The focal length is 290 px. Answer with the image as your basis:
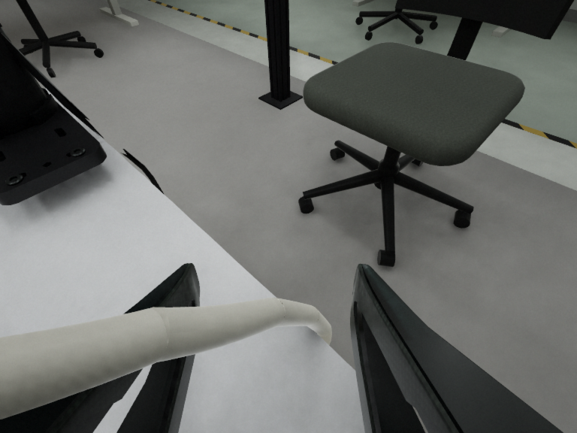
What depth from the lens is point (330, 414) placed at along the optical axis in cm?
12.5

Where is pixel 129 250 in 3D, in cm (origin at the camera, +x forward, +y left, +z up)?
(18.4, 10.0, -2.1)

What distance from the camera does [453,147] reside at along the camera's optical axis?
602 millimetres

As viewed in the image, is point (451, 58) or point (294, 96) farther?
point (294, 96)

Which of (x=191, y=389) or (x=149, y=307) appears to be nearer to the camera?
(x=149, y=307)

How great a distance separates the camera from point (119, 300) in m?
0.16

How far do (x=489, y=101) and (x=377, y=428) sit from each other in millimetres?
832

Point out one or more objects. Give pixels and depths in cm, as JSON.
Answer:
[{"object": "white power strip cord", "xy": [62, 361], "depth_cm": 3.5}, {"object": "chair", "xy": [398, 77], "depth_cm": 79.2}]

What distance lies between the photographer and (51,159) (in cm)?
19.9

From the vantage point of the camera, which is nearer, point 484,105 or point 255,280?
point 255,280

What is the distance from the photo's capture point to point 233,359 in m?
0.14

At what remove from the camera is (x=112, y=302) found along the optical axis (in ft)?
0.53

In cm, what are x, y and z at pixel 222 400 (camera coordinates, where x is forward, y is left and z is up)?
(13.0, 2.9, -8.1)

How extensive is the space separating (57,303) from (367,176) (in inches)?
38.27

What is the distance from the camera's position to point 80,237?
191 mm

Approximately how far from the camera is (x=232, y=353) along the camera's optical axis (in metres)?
0.14

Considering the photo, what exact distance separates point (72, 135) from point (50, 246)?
8.6cm

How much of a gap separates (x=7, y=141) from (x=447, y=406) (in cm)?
29.8
